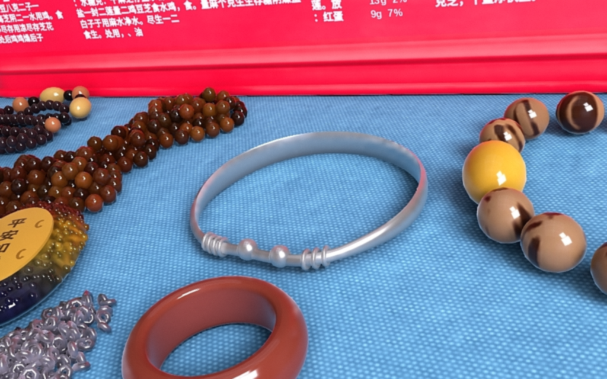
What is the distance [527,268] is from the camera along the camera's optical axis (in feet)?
0.375

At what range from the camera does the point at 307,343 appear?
100mm

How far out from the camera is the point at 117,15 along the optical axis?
0.215 m

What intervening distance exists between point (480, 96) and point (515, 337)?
95 mm

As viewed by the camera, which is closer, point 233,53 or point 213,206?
point 213,206

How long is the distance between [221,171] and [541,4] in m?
0.089

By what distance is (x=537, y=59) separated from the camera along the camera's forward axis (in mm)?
173

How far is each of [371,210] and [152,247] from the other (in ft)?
0.154

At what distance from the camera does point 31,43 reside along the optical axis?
23.5 centimetres

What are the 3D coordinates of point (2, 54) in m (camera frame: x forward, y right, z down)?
(0.243, -0.110, -0.049)

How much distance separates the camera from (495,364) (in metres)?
0.097

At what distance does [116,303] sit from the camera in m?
0.125

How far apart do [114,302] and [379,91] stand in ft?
0.335

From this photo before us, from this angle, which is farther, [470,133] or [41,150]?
[41,150]

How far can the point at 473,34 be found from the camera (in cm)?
17.6

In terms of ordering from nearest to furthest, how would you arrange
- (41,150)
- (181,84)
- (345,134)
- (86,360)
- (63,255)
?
1. (86,360)
2. (63,255)
3. (345,134)
4. (41,150)
5. (181,84)

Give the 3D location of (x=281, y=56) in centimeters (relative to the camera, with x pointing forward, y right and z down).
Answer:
(20.0, -0.6, -4.0)

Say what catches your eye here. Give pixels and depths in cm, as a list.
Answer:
- silver bangle (224, 179): 15.6 cm
- tangled necklace (19, 352): 10.7 cm
- red brown ring (143, 350): 9.8 cm
- dark bead necklace (24, 140): 19.8 cm
- tan bead bracelet (496, 147): 12.9 cm
